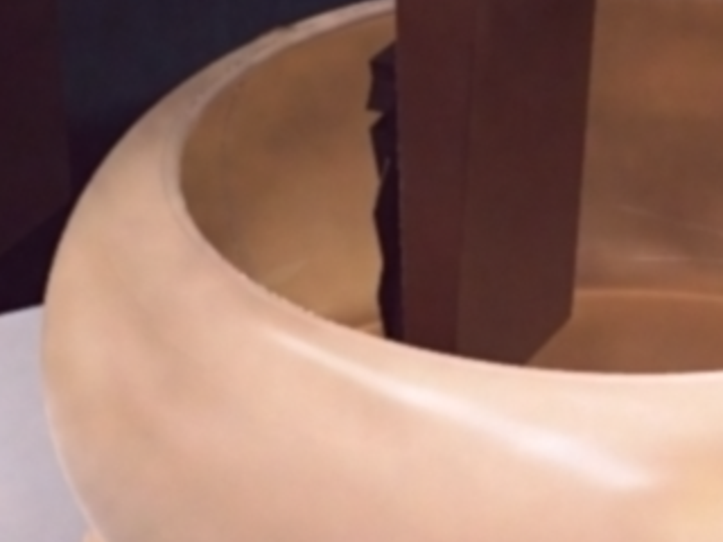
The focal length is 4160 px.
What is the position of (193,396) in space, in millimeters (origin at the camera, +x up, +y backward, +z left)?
(-10, -346, 14)

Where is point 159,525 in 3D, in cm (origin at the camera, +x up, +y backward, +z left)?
(-2.1, -34.9, 1.7)

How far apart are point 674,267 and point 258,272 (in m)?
0.043

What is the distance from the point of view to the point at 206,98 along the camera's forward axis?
0.382m

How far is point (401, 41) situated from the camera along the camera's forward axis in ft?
1.178

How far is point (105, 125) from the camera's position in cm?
153.3

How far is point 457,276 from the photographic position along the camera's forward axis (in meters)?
0.368

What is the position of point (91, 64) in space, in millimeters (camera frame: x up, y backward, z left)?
(75, -1515, 97)

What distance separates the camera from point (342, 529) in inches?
13.25

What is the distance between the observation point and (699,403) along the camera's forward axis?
0.333m

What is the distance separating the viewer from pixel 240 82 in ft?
1.316

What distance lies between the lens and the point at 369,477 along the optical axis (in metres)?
0.336

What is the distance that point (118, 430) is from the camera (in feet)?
1.158

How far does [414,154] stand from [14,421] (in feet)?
0.564
